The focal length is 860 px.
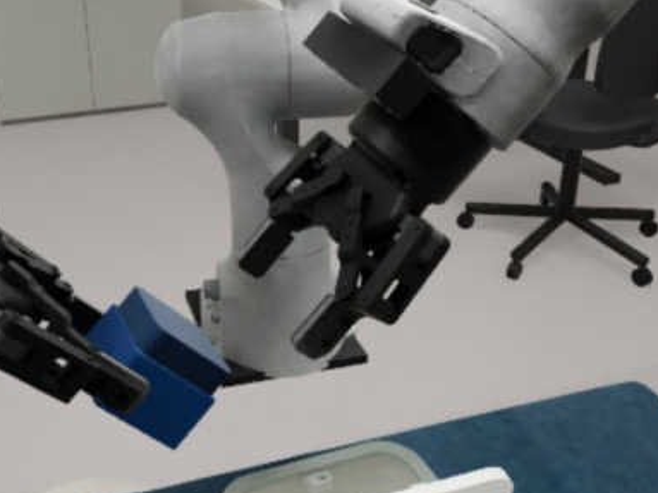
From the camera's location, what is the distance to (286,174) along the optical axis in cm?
57.6

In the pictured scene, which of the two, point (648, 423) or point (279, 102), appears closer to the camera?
point (279, 102)

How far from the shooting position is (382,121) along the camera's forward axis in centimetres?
49.6

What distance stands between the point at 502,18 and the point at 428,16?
1.92 inches

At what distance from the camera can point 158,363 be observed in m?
0.479

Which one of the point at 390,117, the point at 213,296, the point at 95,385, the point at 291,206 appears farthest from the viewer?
the point at 213,296

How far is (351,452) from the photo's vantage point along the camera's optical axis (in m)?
0.603

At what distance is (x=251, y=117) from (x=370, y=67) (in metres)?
0.395

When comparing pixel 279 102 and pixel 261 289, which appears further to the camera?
pixel 261 289

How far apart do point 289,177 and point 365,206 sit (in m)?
0.085

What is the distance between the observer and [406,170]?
1.612ft

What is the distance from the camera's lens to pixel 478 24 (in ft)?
1.563

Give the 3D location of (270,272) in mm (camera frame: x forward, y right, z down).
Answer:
(918, -63, 27)

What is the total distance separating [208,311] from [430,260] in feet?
2.026

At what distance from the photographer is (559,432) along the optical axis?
903mm

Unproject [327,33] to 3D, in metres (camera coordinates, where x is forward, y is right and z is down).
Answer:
(0.497, -0.001, -0.123)

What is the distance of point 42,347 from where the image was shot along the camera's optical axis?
40.5cm
